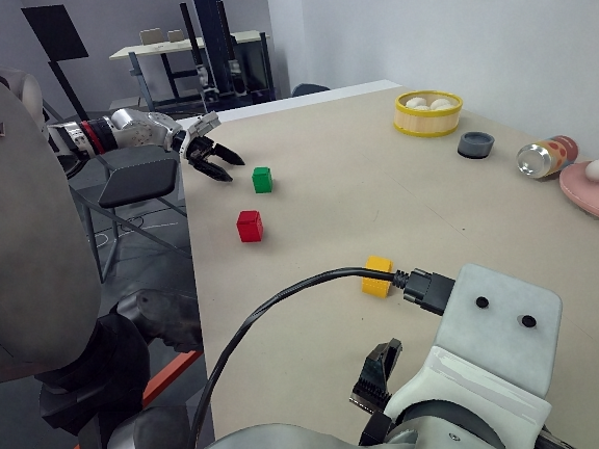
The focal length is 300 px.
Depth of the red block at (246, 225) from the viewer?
0.467 m
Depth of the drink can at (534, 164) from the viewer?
0.527 m
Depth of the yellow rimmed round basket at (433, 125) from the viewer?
0.697 m
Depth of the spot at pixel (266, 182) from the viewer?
0.583 m
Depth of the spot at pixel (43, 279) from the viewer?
0.290 m
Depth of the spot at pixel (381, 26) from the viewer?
1.085 m
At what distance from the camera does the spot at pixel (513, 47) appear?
0.658 m
